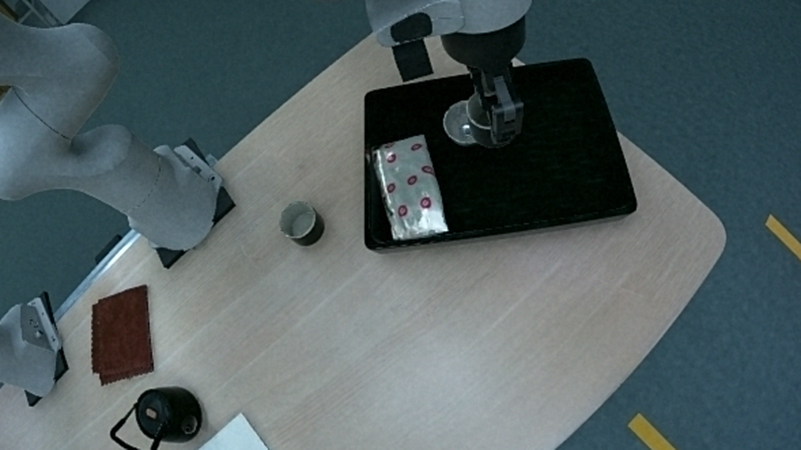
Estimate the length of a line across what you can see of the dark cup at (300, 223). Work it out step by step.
Actual size ~ 6.8 cm
Endpoints: (285, 208), (318, 240)
Apparent size = sqrt((318 - 285)**2 + (240 - 208)**2) = 46 px
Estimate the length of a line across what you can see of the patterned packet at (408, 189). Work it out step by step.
Actual size ~ 7.7 cm
Endpoints: (382, 196), (437, 182)
Apparent size = sqrt((437 - 382)**2 + (196 - 182)**2) = 57 px
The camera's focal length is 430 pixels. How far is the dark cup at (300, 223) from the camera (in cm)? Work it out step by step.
Distance = focal length * actual size / apparent size = 430 * 6.8 / 46 = 63.6 cm
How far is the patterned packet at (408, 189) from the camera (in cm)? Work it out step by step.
Distance = focal length * actual size / apparent size = 430 * 7.7 / 57 = 58.1 cm
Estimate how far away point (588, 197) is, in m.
0.54
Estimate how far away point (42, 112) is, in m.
0.39
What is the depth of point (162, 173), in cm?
58.7
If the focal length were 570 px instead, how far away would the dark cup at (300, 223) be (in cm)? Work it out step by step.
Distance = focal length * actual size / apparent size = 570 * 6.8 / 46 = 84.3 cm
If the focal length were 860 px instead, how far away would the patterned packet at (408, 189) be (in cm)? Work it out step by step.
Distance = focal length * actual size / apparent size = 860 * 7.7 / 57 = 116.2 cm
